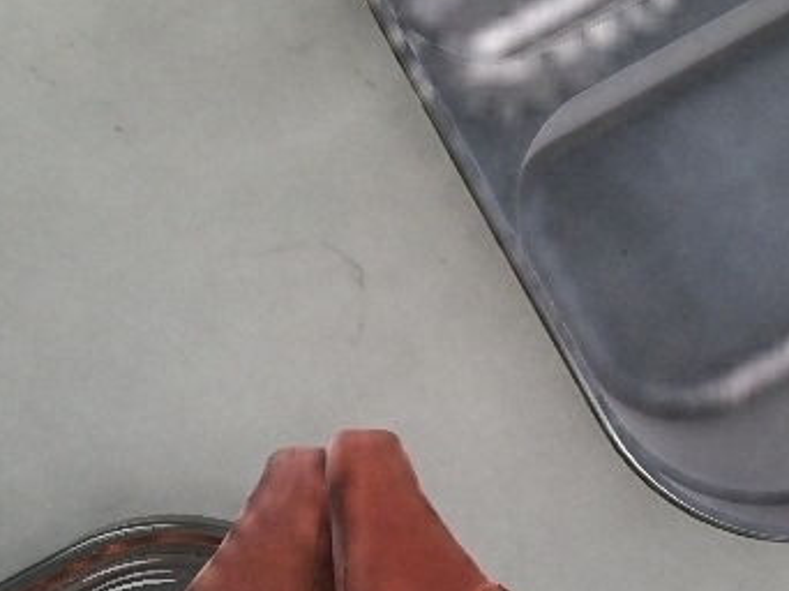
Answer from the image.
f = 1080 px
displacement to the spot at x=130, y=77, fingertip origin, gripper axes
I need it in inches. left 1.5, then up 1.1, then forward 4.7
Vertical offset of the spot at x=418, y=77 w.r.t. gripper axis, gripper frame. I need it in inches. up 1.5
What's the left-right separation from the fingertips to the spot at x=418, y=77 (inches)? right 0.6
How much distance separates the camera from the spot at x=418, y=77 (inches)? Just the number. 6.3
